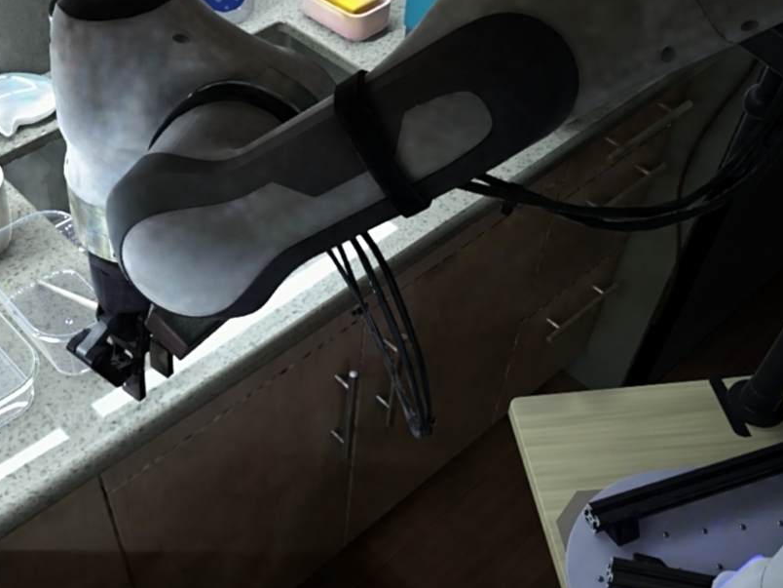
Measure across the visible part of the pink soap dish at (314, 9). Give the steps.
True size ≈ 12.7 cm
Opposite edges: (308, 15), (389, 15)
Size in pixels = 389 − 308 = 81 px
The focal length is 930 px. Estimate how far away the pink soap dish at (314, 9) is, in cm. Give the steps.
Depth = focal length × true size ÷ size in pixels = 930 × 12.7 ÷ 81 = 145.8 cm
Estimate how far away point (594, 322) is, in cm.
194.1
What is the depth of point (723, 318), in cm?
210.3
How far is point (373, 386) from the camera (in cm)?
137.1
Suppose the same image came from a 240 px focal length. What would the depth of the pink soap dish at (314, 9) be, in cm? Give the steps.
Depth = focal length × true size ÷ size in pixels = 240 × 12.7 ÷ 81 = 37.6 cm
